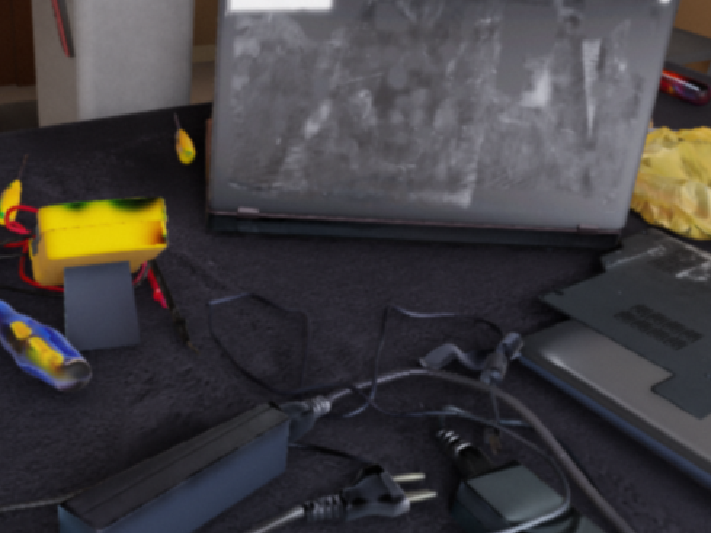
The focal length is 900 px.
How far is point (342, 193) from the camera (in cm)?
70.6
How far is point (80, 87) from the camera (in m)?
0.965
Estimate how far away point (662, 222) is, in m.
0.795
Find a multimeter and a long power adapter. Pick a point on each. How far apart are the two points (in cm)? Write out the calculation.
Multimeter: pixel (121, 228), depth ≈ 53.5 cm
Long power adapter: pixel (182, 493), depth ≈ 43.6 cm
Difference in the image plane ≈ 14.6 cm
Depth difference = 53.5 - 43.6 = 9.9 cm
Distance = √(difference in the image plane² + depth difference²) = √(14.6² + 9.9²) = 17.6 cm
